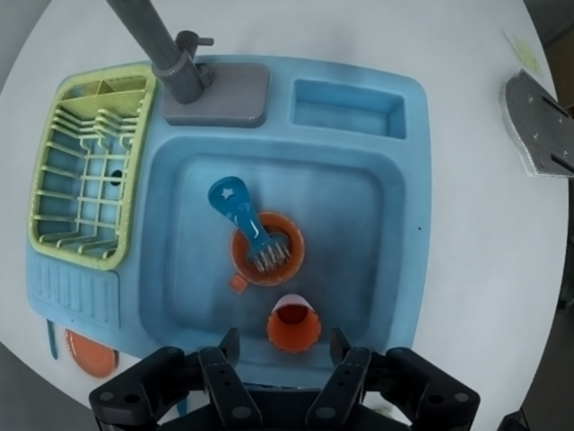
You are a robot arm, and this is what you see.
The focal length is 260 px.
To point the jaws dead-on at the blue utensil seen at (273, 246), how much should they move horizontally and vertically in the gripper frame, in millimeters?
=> left by 10 millimeters, up by 61 millimeters
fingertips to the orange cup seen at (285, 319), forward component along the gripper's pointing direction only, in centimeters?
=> 7.2 centimeters
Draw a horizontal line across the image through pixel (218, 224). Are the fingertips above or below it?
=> below
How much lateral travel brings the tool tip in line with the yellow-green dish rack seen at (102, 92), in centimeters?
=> left by 17.8 centimeters
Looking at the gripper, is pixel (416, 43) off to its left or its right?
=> right
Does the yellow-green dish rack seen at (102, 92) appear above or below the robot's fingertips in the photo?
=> above
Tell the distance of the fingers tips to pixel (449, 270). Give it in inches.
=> 9.1 inches
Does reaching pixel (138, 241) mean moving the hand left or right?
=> left
